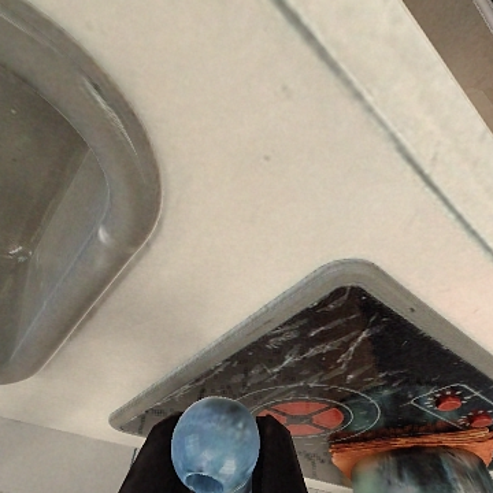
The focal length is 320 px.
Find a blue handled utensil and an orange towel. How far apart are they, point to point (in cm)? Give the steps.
Blue handled utensil: at (222, 445), depth ≈ 7.5 cm
Orange towel: at (485, 440), depth ≈ 19.0 cm
Difference in the image plane ≈ 16.0 cm
Depth difference = 19.0 - 7.5 = 11.5 cm
Straight-line distance = √(difference in the image plane² + depth difference²) = √(16.0² + 11.5²) = 19.7 cm
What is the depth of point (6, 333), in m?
0.161
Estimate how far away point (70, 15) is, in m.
0.061
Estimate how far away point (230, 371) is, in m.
0.147
